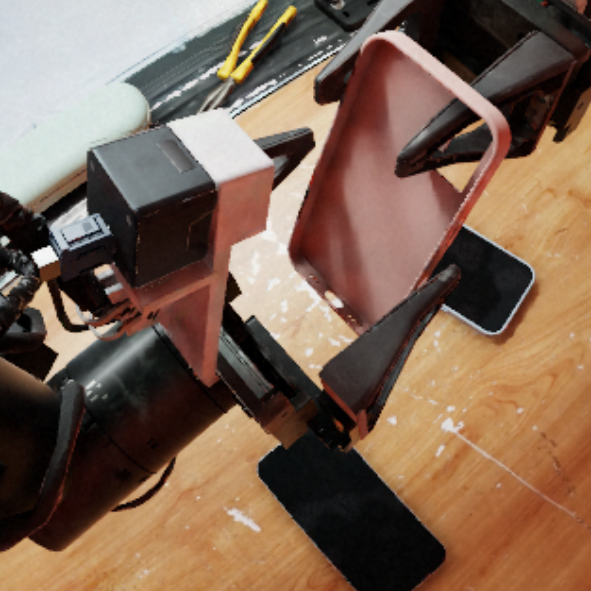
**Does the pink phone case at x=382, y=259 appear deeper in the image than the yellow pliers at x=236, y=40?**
no

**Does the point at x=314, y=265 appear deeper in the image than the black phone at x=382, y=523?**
no

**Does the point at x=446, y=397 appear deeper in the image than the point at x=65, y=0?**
no

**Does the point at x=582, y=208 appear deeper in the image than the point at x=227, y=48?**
no

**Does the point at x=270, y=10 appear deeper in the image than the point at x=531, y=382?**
yes

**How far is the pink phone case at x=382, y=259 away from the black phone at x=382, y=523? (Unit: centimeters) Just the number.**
23.3

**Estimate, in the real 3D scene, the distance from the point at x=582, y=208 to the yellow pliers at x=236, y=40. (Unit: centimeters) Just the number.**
39.1

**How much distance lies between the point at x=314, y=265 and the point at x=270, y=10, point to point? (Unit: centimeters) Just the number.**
41.9

